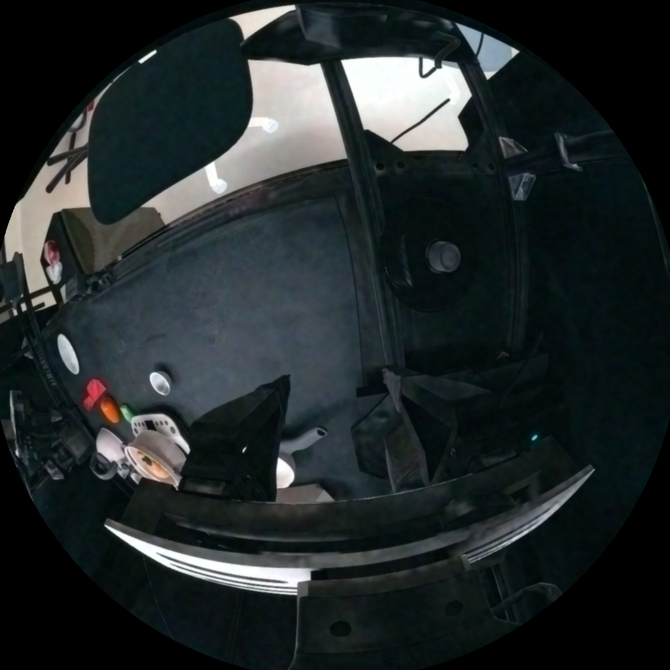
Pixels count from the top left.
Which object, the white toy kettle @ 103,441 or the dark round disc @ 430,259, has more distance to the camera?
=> The white toy kettle
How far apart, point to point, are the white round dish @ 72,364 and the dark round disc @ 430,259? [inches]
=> 28.2 in
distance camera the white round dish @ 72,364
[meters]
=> 0.303 m
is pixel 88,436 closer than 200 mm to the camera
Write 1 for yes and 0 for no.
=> 0
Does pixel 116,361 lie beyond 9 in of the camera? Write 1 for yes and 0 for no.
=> 1
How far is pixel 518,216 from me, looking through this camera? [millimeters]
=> 185 mm
